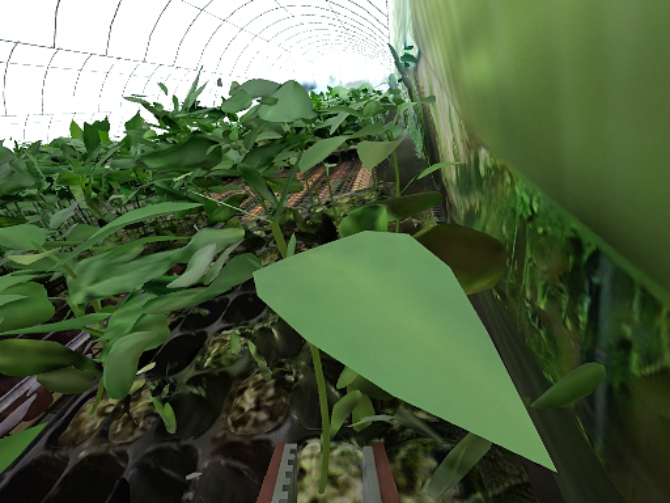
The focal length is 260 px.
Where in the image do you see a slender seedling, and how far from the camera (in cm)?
(395, 316), 2.5 cm

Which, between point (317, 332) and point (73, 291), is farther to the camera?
point (73, 291)

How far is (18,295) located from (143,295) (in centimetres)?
4.4

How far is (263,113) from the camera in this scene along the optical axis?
261 mm

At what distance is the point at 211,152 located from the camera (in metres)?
0.25

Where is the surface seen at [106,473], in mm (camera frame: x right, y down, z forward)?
(-133, 130, 151)

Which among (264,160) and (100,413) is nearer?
(100,413)

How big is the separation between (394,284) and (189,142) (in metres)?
0.29

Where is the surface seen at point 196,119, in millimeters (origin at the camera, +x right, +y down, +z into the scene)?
(-143, -137, 268)

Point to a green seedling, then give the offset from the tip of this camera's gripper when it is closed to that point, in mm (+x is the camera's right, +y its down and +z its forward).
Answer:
(240, 102), offset (-86, -213, 151)

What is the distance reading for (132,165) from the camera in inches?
12.69

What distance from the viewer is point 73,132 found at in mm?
564

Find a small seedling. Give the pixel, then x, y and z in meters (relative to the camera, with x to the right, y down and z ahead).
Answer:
(63,215), at (-0.208, -0.028, 0.198)

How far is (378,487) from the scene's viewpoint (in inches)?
2.88

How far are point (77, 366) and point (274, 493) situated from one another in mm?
109

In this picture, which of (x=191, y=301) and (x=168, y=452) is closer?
(x=191, y=301)

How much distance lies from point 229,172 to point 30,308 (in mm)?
167

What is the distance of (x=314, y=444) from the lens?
0.395 ft

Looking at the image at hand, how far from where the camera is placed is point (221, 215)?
0.24 meters

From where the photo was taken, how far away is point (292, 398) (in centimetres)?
14.1
